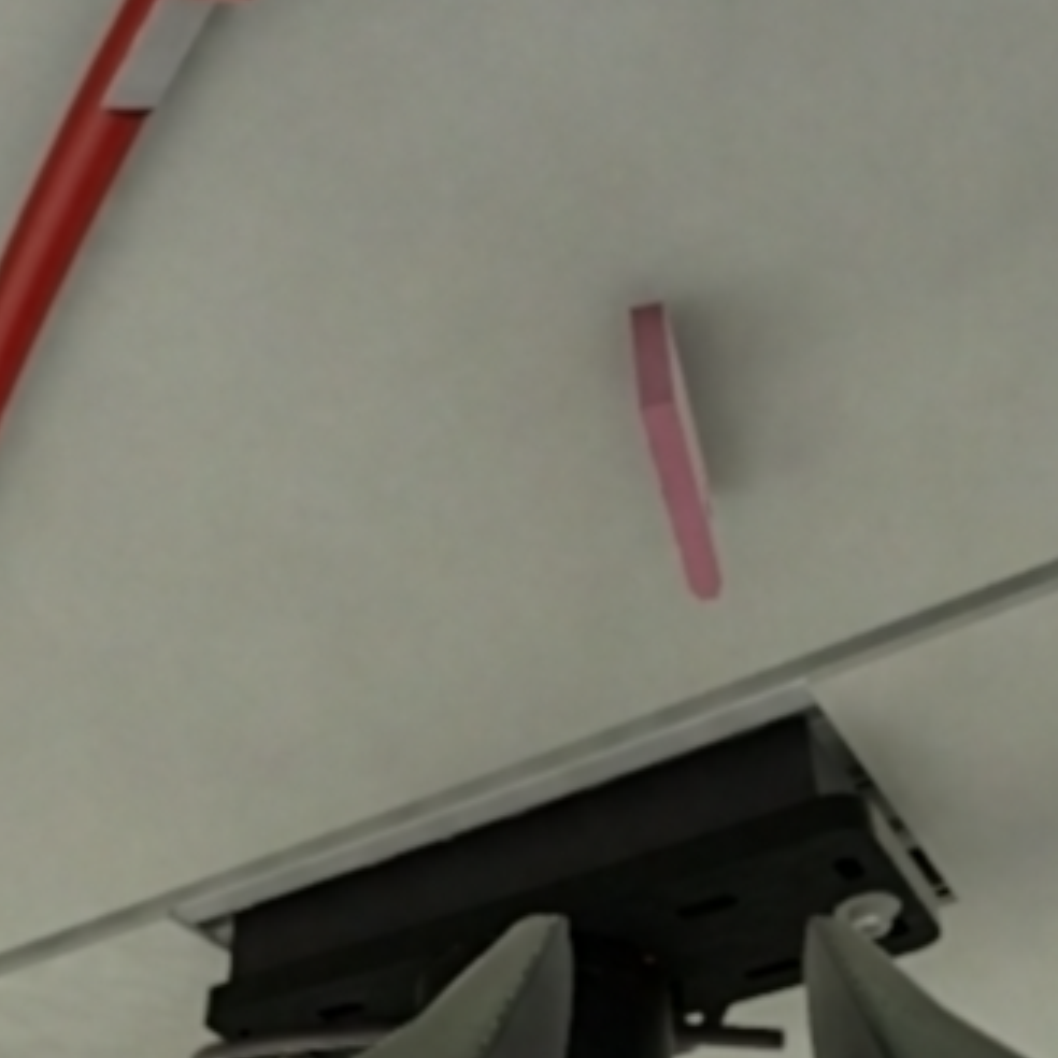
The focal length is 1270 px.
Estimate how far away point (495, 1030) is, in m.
0.101
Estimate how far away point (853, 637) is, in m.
0.283
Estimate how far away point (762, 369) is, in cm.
22.2
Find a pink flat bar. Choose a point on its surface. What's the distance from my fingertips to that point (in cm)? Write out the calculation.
Where the fingertips would meet: at (680, 912), depth ≈ 13.7 cm
Pink flat bar: at (669, 440), depth ≈ 19.6 cm
Forward = object depth − fingertip depth = 19.6 − 13.7 = 5.9 cm
Right of the fingertips ≈ -0.1 cm
Down from the fingertips ≈ -6.3 cm
Straight-line distance = √(forward² + right² + down²) = √(5.9² + (-0.1)² + (-6.3)²) = 8.6 cm
